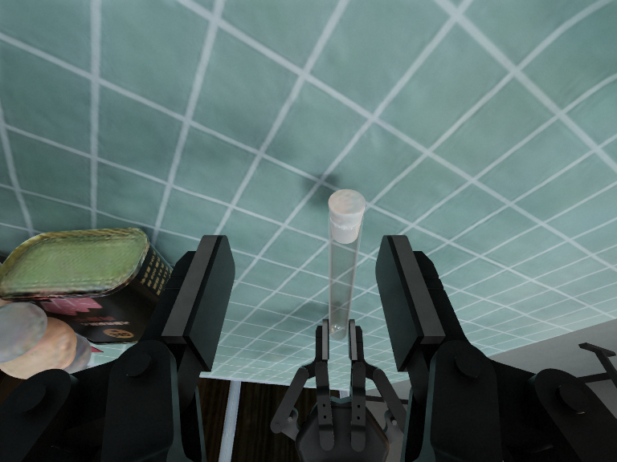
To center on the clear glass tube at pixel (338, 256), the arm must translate right.
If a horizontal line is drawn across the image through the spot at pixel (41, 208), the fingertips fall below it.
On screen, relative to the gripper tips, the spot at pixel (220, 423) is lower.
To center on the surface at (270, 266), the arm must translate left.
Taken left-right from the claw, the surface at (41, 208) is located 17.6cm left.
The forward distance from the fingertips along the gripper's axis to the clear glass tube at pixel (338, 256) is 5.1cm.
